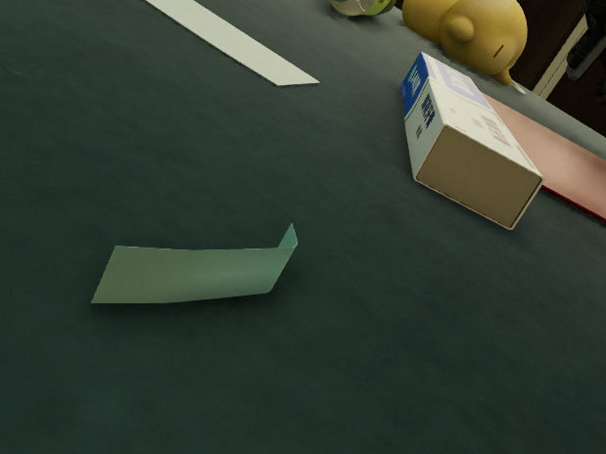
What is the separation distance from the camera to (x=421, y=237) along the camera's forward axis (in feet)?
0.955

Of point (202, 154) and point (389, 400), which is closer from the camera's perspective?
point (389, 400)

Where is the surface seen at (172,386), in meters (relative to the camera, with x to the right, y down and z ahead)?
(-0.029, 0.036, 0.146)

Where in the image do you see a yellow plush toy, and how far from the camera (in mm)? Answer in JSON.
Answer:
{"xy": [491, 14], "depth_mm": 879}

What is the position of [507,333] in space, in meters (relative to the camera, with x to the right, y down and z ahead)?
(0.081, 0.042, 0.251)

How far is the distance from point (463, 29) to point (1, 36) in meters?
0.731

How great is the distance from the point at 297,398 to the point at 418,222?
0.160 m

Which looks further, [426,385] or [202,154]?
[202,154]

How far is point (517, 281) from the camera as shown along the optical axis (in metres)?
0.302

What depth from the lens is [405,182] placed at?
34.6cm

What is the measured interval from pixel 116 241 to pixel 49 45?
0.438 feet

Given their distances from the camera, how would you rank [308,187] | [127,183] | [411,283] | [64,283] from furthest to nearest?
1. [308,187]
2. [411,283]
3. [127,183]
4. [64,283]

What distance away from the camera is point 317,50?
0.524 m

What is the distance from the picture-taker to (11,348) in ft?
0.440

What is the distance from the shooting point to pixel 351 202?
287 mm

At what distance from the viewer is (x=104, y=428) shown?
5.07 inches

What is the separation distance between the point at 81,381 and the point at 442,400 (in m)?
0.106

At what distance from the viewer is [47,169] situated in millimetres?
194

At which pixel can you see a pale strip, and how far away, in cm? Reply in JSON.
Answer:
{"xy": [263, 265], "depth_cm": 18.3}
